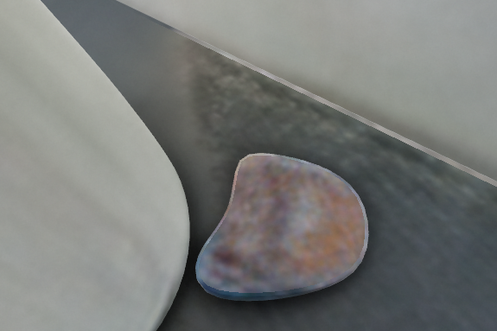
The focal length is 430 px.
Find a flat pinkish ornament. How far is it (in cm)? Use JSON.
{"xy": [270, 257], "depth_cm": 14.9}
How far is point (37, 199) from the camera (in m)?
0.081
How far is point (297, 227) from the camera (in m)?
0.156
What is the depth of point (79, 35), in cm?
22.5
